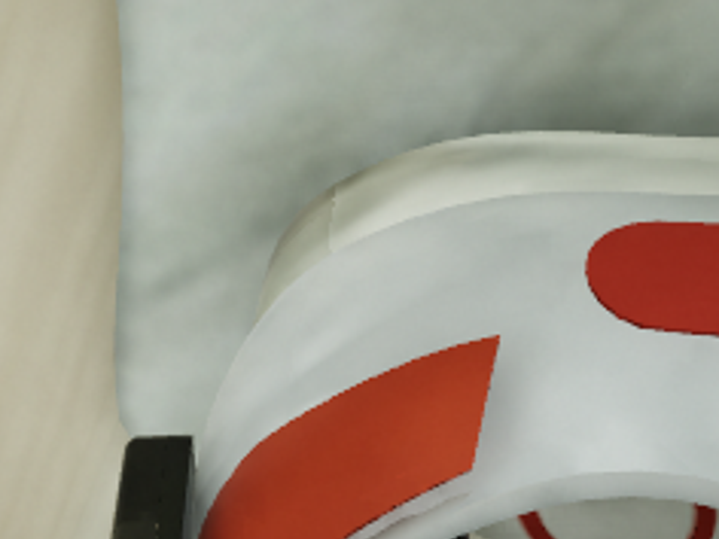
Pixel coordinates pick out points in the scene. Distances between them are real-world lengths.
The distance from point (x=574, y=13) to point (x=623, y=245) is 5.4 centimeters.
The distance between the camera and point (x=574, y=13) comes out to 21.1 centimeters.
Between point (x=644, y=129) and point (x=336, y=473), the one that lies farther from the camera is point (x=644, y=129).
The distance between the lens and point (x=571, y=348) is 15.9 centimeters.
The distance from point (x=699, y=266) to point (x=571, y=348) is 1.6 centimeters.
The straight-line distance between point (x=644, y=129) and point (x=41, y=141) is 8.1 centimeters.
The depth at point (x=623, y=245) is 16.6 centimeters.
